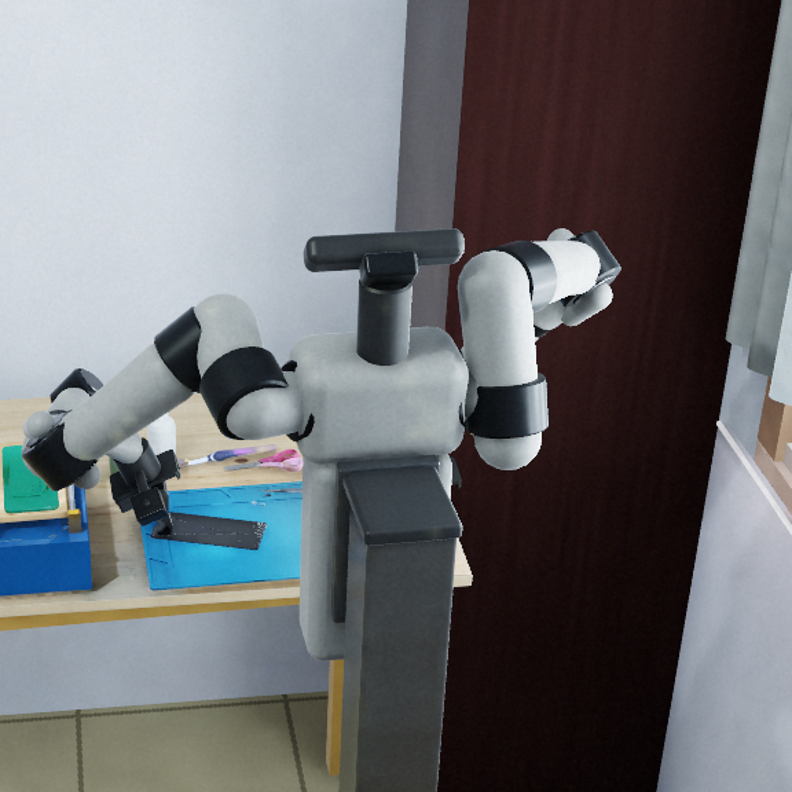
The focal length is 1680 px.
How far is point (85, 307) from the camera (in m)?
2.97
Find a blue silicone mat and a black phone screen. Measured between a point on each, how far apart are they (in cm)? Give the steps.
Blue silicone mat: pixel (219, 560), depth ≈ 242.2 cm
Black phone screen: pixel (189, 524), depth ≈ 249.5 cm
Difference across the image ≈ 6.7 cm
Depth difference = 249.5 − 242.2 = 7.3 cm
Distance = √(difference across the image² + depth difference²) = √(6.7² + 7.3²) = 9.9 cm
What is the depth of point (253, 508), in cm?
254.2
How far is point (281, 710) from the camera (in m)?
3.43
